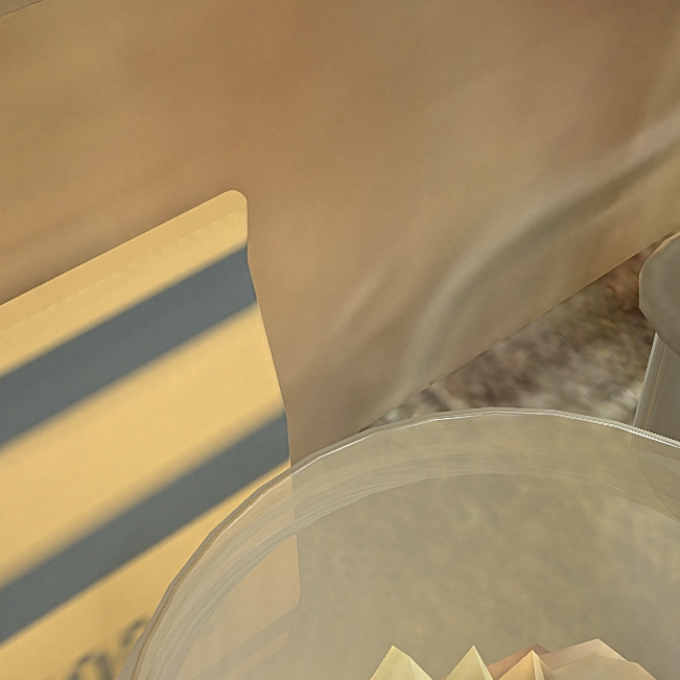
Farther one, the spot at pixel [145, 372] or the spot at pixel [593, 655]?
The spot at pixel [145, 372]
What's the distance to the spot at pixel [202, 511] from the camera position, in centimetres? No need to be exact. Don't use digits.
Twenty-one centimetres
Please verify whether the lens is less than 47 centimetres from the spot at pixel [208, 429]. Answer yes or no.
Yes
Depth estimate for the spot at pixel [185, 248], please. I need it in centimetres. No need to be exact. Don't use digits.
Eighteen centimetres
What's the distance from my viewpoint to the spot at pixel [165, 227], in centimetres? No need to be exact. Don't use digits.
Seventeen centimetres
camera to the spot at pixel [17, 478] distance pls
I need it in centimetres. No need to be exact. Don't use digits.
Eighteen centimetres
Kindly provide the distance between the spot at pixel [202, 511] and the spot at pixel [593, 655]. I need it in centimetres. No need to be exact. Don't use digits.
Eight centimetres
